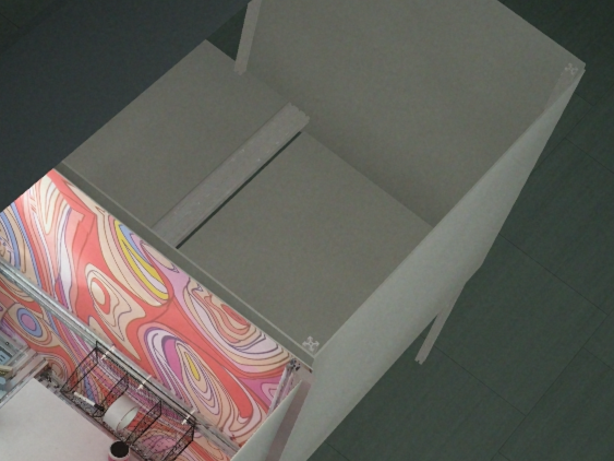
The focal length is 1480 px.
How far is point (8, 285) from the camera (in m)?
4.176
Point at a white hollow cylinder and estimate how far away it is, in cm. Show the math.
Position in the image: (119, 416)
Edge pixels: (110, 426), (132, 400)
Apparent span = √((132 − 110)² + (426 − 400)²) = 34 px
Physical span ≈ 9.2 cm
Distance from the camera = focal length × physical span / apparent span = 1480 × 9.2 / 34 = 400.5 cm
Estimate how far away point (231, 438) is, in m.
3.955
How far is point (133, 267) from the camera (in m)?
3.637
